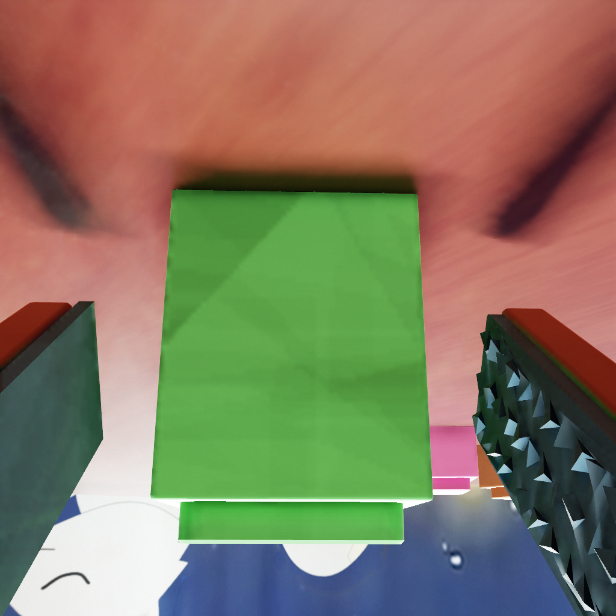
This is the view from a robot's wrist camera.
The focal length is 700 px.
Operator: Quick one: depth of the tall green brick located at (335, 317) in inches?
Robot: About 3.3 inches
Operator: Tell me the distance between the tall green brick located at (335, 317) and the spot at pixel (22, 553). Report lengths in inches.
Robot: About 1.7 inches
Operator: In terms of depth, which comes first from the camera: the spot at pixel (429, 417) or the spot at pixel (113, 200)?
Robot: The spot at pixel (113, 200)
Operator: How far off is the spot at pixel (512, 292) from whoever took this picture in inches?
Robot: About 5.0 inches
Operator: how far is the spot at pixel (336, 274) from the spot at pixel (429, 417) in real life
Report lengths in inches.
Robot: About 6.9 inches
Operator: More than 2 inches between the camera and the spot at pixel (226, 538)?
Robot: Yep
